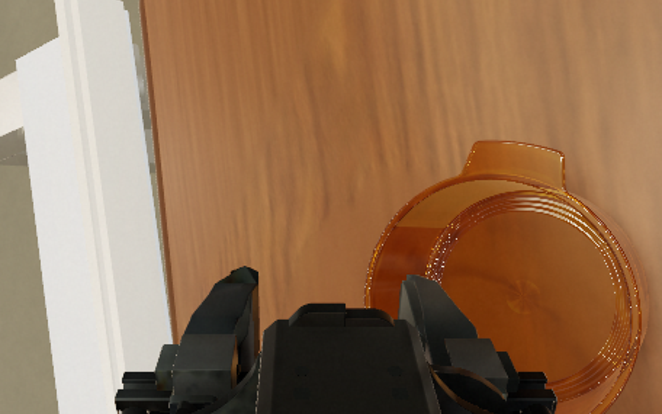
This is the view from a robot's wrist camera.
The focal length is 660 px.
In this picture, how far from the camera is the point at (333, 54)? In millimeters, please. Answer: approx. 276 millimeters
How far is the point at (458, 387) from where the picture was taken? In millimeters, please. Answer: approx. 133 millimeters
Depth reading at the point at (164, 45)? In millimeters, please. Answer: approx. 329 millimeters
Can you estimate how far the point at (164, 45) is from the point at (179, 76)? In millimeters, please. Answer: approx. 19 millimeters
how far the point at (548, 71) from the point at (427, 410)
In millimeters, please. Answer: approx. 164 millimeters
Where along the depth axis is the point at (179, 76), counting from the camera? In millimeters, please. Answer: approx. 324 millimeters
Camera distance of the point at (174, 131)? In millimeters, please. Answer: approx. 326 millimeters
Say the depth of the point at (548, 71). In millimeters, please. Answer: approx. 230 millimeters
